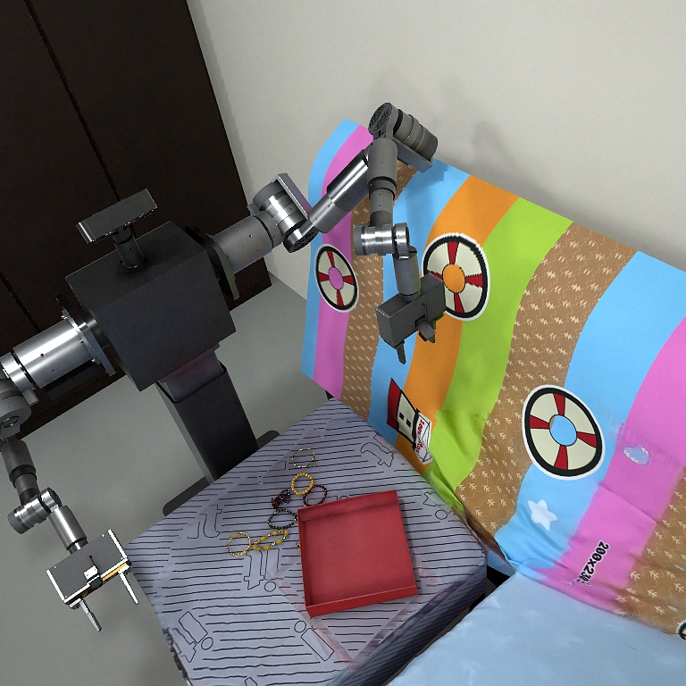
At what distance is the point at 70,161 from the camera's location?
2186mm

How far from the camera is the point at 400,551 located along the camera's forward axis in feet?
4.989

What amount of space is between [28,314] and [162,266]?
48.54 inches

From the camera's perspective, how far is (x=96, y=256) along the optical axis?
95.22 inches

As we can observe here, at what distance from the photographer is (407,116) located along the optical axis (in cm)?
139.0

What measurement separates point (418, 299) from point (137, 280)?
23.50 inches

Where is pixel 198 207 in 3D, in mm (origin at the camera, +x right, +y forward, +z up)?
(-571, 2587, 536)

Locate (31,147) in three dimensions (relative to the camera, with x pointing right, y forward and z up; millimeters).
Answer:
(-995, 2089, 624)

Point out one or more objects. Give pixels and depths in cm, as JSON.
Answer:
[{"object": "red box", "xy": [350, 573], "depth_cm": 150.1}]

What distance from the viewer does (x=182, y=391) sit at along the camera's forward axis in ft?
5.306

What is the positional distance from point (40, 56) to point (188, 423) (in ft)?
4.030

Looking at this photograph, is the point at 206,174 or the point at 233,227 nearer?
the point at 233,227

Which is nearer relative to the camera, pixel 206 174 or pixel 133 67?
pixel 133 67

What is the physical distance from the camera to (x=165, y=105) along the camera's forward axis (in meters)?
2.296

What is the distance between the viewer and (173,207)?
2517 millimetres

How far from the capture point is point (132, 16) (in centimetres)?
208.3

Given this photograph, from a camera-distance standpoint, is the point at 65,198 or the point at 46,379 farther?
the point at 65,198

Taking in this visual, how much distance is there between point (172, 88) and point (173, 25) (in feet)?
0.664
